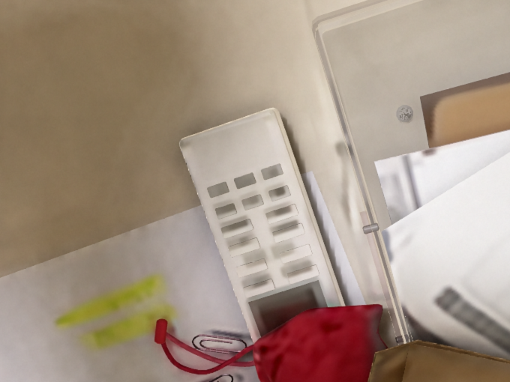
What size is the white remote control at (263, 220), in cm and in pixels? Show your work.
Physical span: about 9.1 cm
Edge pixels: (226, 122), (298, 313)
Span in the image = sqrt((298 - 226)^2 + (313 - 122)^2) = 204 px
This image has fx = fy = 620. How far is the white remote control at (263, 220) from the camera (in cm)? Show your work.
Depth = focal length * physical span / span in the image = 620 * 9.1 / 204 = 27.7 cm
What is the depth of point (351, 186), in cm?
29.2
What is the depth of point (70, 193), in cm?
29.7
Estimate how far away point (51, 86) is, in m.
0.287
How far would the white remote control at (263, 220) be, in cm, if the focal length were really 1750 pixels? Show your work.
Depth = focal length * physical span / span in the image = 1750 * 9.1 / 204 = 78.1 cm
